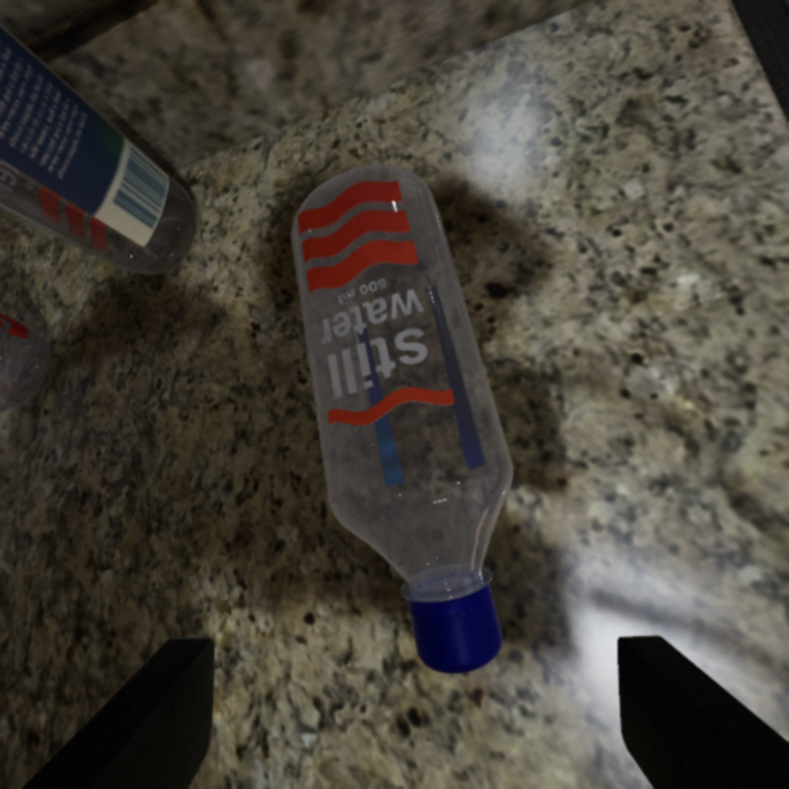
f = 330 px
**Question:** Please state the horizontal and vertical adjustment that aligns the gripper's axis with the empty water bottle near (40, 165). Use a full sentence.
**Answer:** Aligning the claw with the empty water bottle near (40, 165) in the gripper frame takes 0.165m to the left and 0.166m up.

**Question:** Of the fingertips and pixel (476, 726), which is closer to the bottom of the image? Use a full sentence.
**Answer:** Pixel (476, 726) is nearer the bottom of the image than the fingertips.

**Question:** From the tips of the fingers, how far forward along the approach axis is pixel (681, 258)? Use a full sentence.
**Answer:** The along-axis distance from the fingertips to pixel (681, 258) works out to 0.060m.

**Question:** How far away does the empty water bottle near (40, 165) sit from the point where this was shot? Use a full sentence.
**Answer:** In this image, the depth of the empty water bottle near (40, 165) is roughly 0.148m.

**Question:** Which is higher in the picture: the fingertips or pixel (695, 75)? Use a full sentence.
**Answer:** Pixel (695, 75) is higher in the picture.

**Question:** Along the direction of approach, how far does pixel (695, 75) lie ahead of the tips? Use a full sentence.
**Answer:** Moving straight along its axis, the tool tip reaches the level of pixel (695, 75) after 0.068m.

